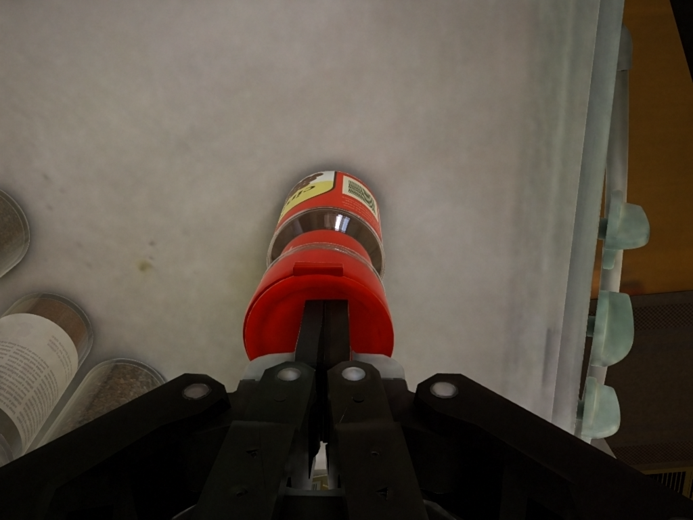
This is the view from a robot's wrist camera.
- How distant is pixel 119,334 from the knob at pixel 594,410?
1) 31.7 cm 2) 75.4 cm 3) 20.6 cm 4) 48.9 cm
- 1
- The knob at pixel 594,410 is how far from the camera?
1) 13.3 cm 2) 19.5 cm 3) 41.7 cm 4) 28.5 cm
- 3
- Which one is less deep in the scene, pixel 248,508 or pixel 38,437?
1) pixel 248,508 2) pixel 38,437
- 1
